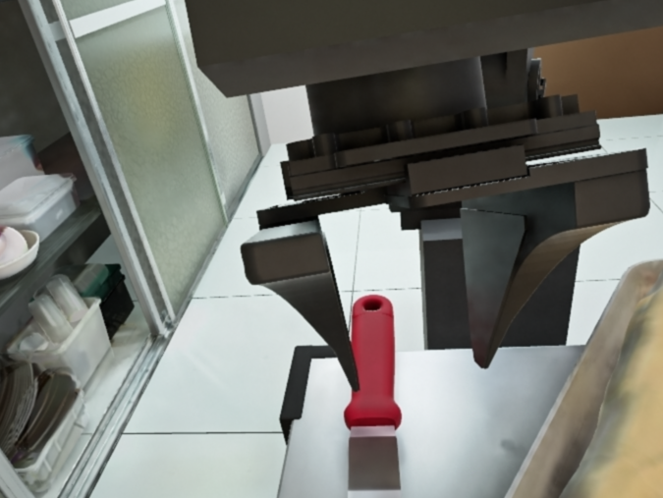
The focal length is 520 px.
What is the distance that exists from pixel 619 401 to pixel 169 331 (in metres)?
1.720

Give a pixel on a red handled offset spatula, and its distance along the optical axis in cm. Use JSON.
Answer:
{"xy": [365, 497], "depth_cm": 26.7}

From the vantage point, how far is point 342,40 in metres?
0.075

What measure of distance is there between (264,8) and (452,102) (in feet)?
0.279

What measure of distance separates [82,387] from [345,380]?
1433 millimetres

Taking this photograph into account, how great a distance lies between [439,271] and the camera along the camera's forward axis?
49.4 centimetres

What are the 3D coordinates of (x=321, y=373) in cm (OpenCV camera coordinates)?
(-0.7, 8.4, 34.9)

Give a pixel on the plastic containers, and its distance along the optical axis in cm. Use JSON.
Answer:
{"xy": [62, 324], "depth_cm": 150.0}

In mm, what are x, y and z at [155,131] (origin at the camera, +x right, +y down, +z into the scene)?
(-590, -396, 1748)

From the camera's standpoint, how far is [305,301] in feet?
0.540

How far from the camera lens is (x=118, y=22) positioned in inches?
60.86

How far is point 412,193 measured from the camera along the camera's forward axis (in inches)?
4.96

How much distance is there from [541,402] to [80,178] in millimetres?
1728

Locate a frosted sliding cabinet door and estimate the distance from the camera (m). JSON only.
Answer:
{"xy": [177, 193], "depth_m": 1.884}

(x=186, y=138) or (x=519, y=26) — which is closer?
(x=519, y=26)

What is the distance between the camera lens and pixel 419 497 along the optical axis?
26.6cm

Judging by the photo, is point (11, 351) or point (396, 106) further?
point (11, 351)

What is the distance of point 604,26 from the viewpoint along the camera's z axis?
0.092 meters

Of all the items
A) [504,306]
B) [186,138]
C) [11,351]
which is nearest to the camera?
[504,306]

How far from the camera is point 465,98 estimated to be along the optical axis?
0.490ft
